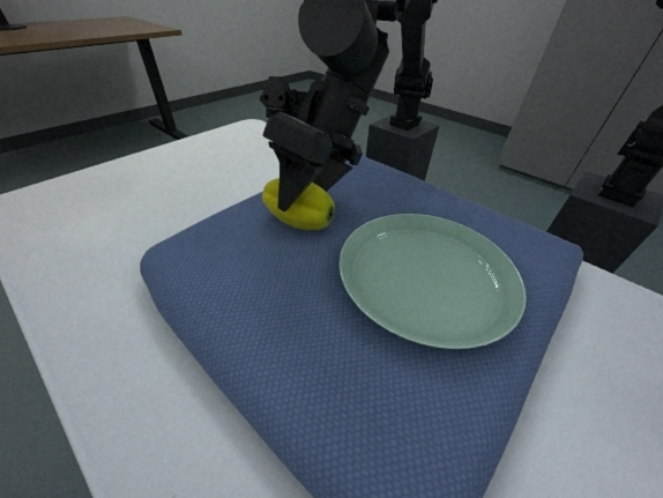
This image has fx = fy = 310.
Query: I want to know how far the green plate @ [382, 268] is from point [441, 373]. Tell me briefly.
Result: The distance is about 13.1 cm.
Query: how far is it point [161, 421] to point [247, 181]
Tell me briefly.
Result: Around 43.1 cm, point to point.
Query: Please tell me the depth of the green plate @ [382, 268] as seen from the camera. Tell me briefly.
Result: Approximately 36.4 cm.
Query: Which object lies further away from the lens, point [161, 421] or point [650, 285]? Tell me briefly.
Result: My answer is point [650, 285].
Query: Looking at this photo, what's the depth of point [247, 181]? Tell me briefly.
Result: It's 60.3 cm away.
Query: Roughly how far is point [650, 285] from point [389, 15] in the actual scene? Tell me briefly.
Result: I get 187.9 cm.
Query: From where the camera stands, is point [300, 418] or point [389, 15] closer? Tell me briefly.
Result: Point [300, 418] sits closer.
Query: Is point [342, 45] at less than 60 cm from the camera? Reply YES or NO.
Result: YES.
